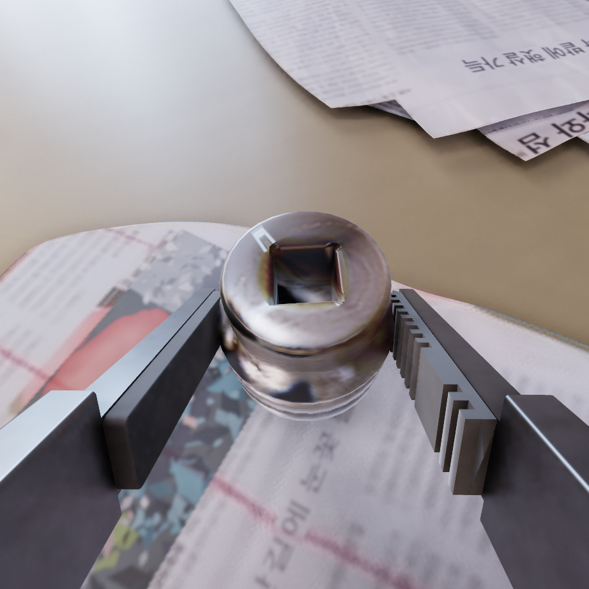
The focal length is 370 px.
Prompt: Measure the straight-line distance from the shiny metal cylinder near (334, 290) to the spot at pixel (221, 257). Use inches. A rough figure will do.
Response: 3 inches

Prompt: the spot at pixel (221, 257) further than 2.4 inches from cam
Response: Yep

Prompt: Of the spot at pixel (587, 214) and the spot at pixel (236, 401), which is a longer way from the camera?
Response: The spot at pixel (587, 214)

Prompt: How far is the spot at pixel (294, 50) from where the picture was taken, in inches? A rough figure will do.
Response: 9 inches

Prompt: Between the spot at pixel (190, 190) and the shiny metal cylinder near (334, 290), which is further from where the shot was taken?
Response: The spot at pixel (190, 190)

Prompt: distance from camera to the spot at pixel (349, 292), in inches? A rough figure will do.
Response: 3 inches

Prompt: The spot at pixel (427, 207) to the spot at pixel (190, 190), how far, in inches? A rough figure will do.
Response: 4 inches

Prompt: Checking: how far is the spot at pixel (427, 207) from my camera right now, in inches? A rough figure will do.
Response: 7 inches

